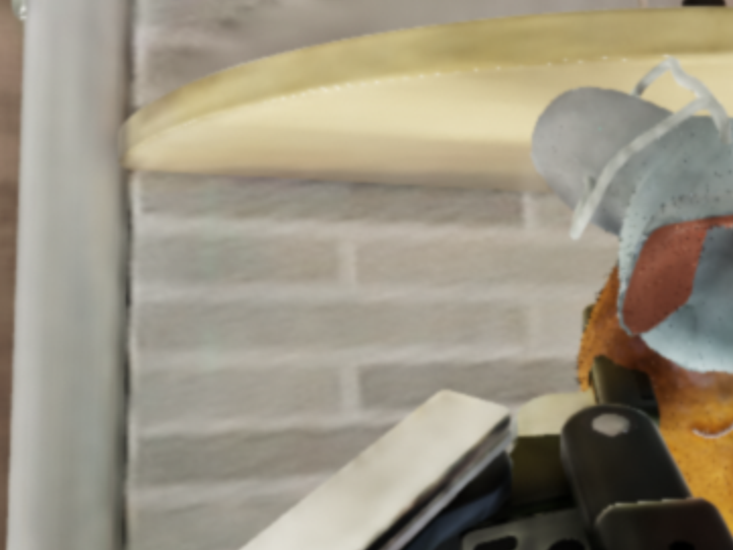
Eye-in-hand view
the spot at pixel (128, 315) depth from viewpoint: 26.0 cm
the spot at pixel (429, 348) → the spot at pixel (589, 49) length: 12.8 cm
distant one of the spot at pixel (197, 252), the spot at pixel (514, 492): The spot at pixel (197, 252)
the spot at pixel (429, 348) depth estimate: 28.3 cm
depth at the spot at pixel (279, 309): 27.1 cm
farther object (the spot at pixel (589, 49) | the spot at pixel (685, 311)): The spot at pixel (589, 49)
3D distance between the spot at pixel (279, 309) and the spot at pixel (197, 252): 2.5 cm
